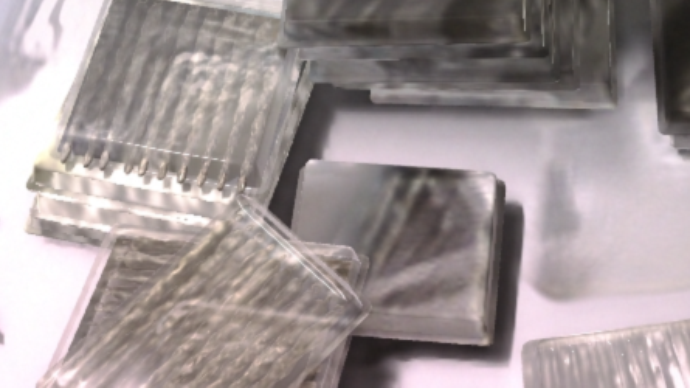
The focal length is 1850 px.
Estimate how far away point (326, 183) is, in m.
1.251
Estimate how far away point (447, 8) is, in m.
1.250
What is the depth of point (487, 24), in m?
1.248
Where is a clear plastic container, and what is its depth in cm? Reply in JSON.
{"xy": [203, 103], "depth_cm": 124.8}
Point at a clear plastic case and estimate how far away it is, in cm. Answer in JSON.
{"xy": [450, 294], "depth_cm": 119.8}
